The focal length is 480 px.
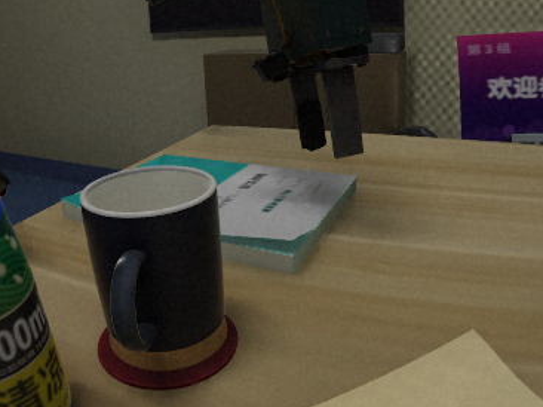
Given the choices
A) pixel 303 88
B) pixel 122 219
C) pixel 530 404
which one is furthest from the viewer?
pixel 303 88

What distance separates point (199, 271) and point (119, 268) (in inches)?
1.93

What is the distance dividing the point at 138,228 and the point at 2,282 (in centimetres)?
7.4

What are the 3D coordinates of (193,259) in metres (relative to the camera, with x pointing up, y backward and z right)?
(-0.029, -0.246, -0.040)

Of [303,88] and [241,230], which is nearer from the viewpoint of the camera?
[241,230]

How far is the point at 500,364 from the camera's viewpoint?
0.665 feet

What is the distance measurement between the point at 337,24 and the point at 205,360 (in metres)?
0.243

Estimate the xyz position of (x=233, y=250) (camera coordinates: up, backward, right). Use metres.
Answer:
(-0.038, -0.387, -0.030)

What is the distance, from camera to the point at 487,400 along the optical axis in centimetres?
18.7

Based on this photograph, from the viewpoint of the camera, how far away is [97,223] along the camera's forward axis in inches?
9.13

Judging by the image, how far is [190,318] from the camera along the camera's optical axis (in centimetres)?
25.7

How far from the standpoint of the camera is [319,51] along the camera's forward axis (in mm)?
344

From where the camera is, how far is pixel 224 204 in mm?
462

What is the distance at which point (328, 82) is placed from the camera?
0.355 metres

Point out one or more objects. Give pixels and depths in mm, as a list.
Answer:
- black mug [162, 241]: 232 mm
- red coaster [141, 378]: 258 mm

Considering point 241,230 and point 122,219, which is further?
point 241,230

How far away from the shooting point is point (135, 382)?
0.254 meters
